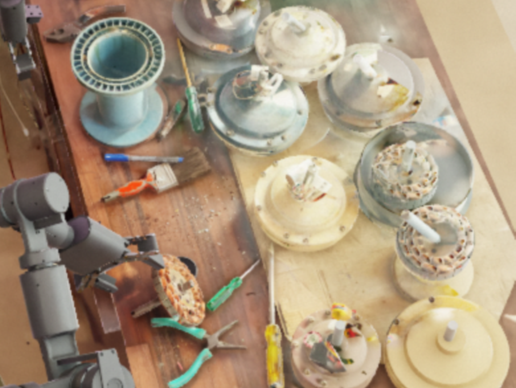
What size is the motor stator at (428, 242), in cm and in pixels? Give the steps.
Physical span ≈ 12.9 cm
Edges: (394, 242), (474, 242)
Apparent span = 474 - 394 = 80 px
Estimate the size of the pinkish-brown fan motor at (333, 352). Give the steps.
Physical span ≈ 14.7 cm
Edges: (302, 320), (366, 385)
Apparent span = √((366 - 302)² + (385 - 320)²) = 91 px
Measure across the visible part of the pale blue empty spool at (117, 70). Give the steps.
Physical span ≈ 23.3 cm
Edges: (114, 17), (123, 148)
Apparent span = √((123 - 114)² + (148 - 17)²) = 131 px
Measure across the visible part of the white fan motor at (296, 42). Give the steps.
Physical span ≈ 16.0 cm
Edges: (260, 24), (339, 63)
Apparent span = √((339 - 260)² + (63 - 24)²) = 88 px
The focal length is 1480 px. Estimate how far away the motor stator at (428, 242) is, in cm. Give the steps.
Depth = focal length · physical span / apparent span = 1480 · 12.9 / 80 = 238.7 cm
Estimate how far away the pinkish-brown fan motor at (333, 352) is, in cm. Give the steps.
Depth = focal length · physical span / apparent span = 1480 · 14.7 / 91 = 239.1 cm
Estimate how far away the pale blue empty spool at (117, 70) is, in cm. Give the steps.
Depth = focal length · physical span / apparent span = 1480 · 23.3 / 131 = 263.2 cm
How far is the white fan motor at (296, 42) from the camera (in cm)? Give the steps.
Depth = focal length · physical span / apparent span = 1480 · 16.0 / 88 = 269.1 cm
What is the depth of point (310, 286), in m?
2.503
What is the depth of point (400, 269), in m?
2.496
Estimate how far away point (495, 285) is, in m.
2.486
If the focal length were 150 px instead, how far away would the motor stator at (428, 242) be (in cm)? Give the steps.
Depth = focal length · physical span / apparent span = 150 · 12.9 / 80 = 24.2 cm
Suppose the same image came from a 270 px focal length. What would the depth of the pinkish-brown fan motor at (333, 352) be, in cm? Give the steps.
Depth = focal length · physical span / apparent span = 270 · 14.7 / 91 = 43.6 cm
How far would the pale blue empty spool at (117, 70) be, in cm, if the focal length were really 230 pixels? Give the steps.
Depth = focal length · physical span / apparent span = 230 · 23.3 / 131 = 40.9 cm
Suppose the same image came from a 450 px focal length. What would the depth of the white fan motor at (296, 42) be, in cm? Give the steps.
Depth = focal length · physical span / apparent span = 450 · 16.0 / 88 = 81.8 cm
